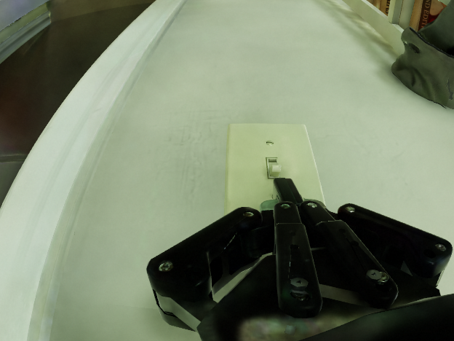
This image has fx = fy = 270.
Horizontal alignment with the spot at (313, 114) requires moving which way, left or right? right
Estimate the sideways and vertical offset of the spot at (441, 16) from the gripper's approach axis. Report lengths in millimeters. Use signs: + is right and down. [251, -193]
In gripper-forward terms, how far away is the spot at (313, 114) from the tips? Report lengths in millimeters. 128
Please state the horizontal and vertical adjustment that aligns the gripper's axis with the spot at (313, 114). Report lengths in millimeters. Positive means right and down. [59, -39]
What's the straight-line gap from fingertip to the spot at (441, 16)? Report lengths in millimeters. 345
